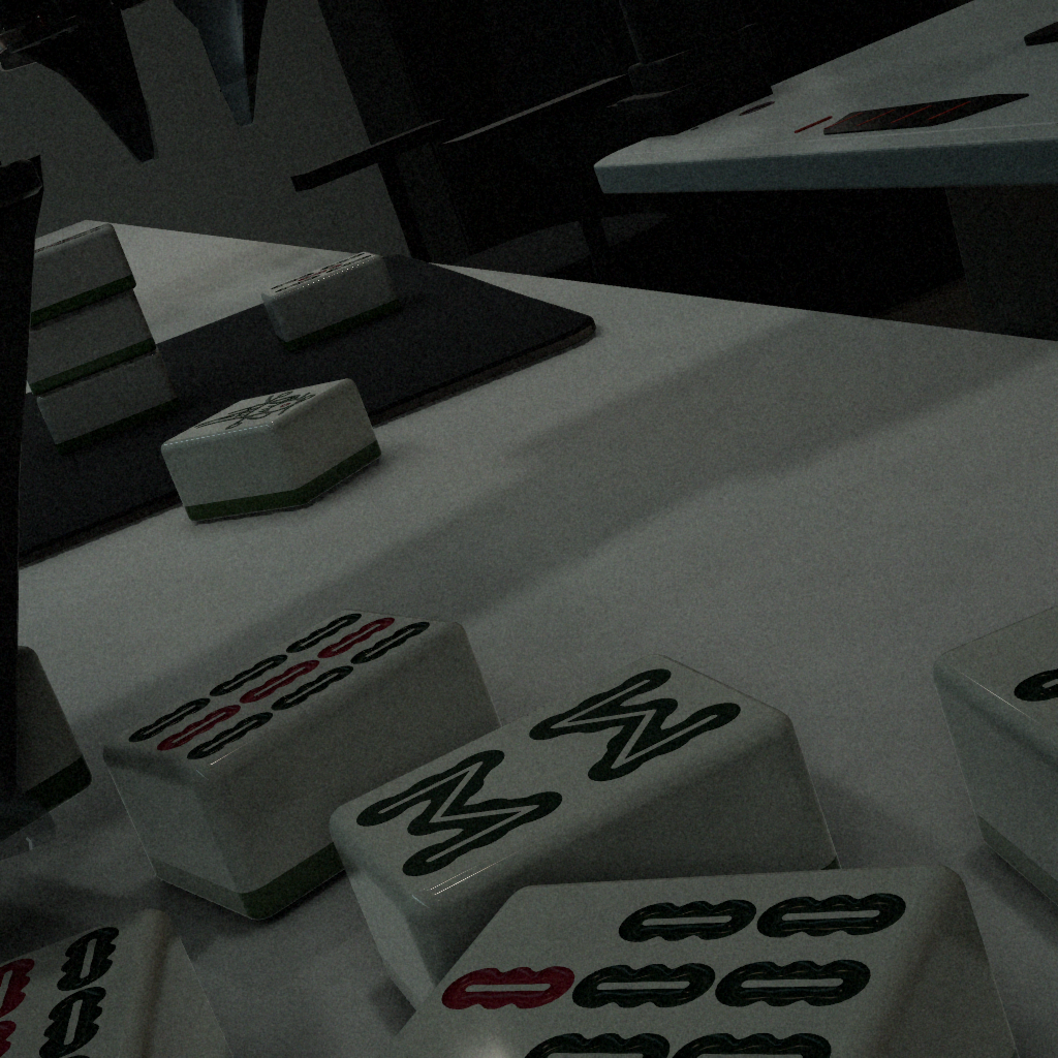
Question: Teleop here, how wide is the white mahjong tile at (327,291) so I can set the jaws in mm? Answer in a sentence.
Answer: That'd be about 47 millimeters.

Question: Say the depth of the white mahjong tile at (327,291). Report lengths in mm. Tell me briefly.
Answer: Somewhere near 671 millimeters.

